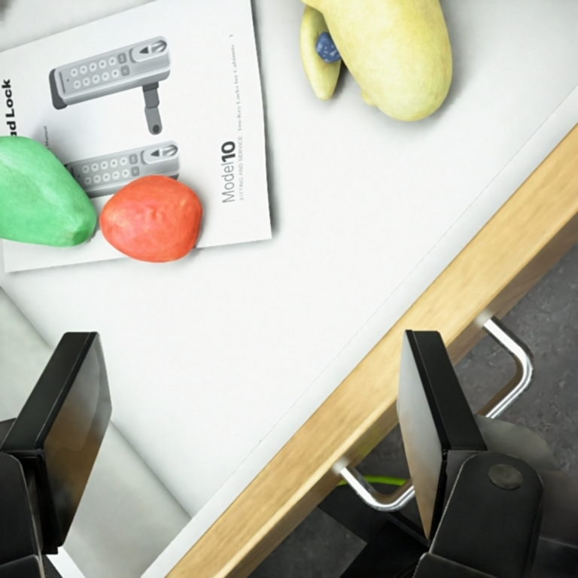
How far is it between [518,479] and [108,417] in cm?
8.5

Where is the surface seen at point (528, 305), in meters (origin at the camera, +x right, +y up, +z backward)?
(0.357, -0.025, -1.025)

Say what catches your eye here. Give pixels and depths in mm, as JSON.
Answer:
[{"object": "pale yellow plush", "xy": [409, 59], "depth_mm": 304}, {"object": "red-orange lumpy ball", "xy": [141, 220], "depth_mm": 377}]

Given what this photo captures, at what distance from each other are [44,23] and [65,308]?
0.627ft

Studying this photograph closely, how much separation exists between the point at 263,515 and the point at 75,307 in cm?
25.2

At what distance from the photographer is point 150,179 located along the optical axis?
15.62 inches

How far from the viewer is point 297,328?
39.5 cm

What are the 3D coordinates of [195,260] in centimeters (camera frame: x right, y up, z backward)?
(-5.7, 1.8, -42.2)

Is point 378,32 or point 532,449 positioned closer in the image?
point 532,449

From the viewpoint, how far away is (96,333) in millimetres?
137

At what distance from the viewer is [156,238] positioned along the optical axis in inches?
15.01

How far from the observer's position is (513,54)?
331mm

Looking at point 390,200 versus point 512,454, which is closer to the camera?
point 512,454

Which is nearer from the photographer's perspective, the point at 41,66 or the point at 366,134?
the point at 366,134

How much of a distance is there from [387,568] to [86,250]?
2.255ft

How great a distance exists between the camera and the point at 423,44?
303 millimetres

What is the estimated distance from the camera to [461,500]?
3.73 inches

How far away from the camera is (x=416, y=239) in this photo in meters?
0.359
